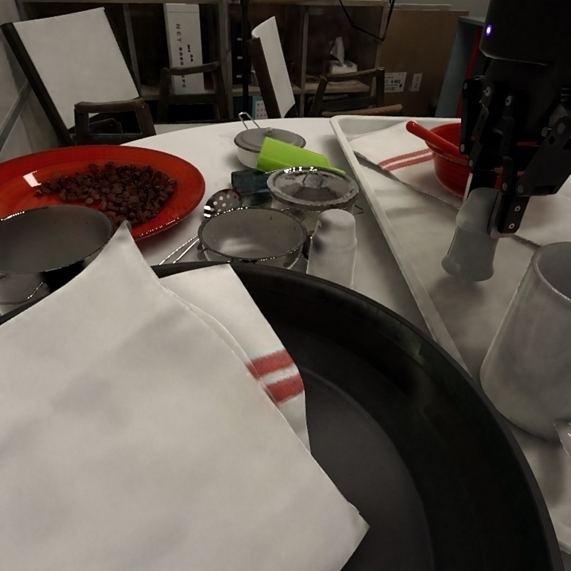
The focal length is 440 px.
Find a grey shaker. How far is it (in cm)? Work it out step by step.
Pixel: (463, 258)
Edges: (465, 280), (480, 187)
Apparent span = sqrt((480 - 465)^2 + (280 - 187)^2) = 94 px
Physical span: about 7.7 cm
Depth = focal length * physical span / apparent span = 440 * 7.7 / 94 = 36.0 cm
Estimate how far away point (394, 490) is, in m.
0.24
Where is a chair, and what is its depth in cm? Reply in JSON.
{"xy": [90, 55], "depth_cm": 151.6}
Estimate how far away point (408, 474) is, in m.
0.25
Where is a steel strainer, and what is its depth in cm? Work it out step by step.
Pixel: (232, 192)
Edges: (204, 207), (240, 195)
Apparent span = sqrt((240 - 204)^2 + (207 - 195)^2) = 38 px
Physical span: about 4.3 cm
Depth = focal length * physical span / apparent span = 440 * 4.3 / 38 = 49.8 cm
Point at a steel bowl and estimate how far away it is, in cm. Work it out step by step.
Pixel: (224, 239)
Edges: (197, 232), (305, 239)
Apparent span = sqrt((305 - 197)^2 + (239 - 232)^2) = 108 px
Physical span: about 9.4 cm
Depth = focal length * physical span / apparent span = 440 * 9.4 / 108 = 38.3 cm
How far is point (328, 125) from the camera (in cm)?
76.4
